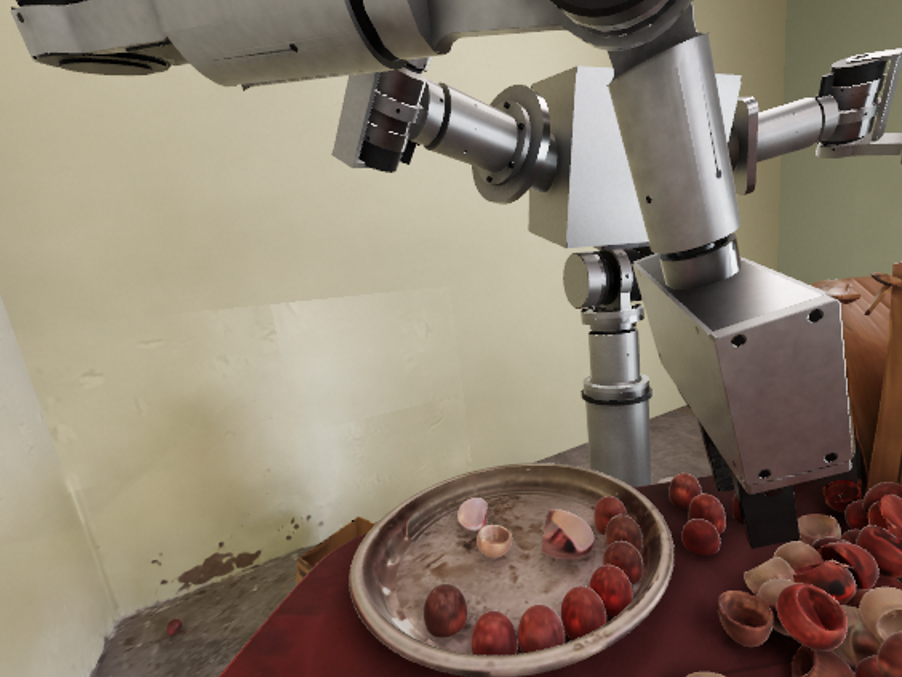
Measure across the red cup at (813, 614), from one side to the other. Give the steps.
True size ≈ 3.4 cm
Edges: (791, 636), (831, 597)
Apparent size = √((831 - 791)² + (636 - 597)²) = 56 px
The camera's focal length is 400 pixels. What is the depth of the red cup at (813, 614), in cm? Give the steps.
Depth = focal length · true size / apparent size = 400 · 3.4 / 56 = 24.3 cm
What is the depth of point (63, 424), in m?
1.205
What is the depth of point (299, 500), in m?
1.571
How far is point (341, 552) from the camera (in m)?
0.389
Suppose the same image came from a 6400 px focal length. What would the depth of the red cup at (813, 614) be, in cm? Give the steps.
Depth = focal length · true size / apparent size = 6400 · 3.4 / 56 = 388.6 cm
